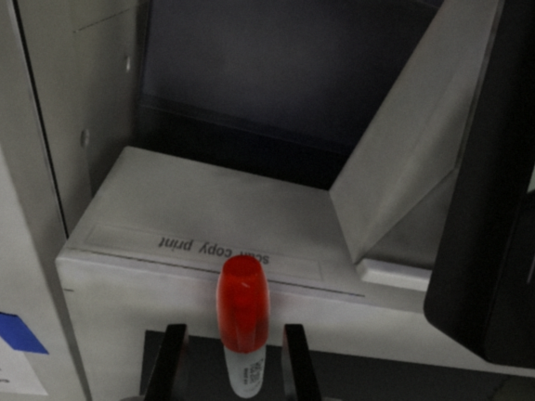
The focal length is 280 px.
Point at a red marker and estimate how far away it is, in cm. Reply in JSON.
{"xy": [250, 371], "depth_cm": 14.1}
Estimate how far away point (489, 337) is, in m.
0.073
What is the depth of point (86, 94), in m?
0.155
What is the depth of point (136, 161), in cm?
16.6
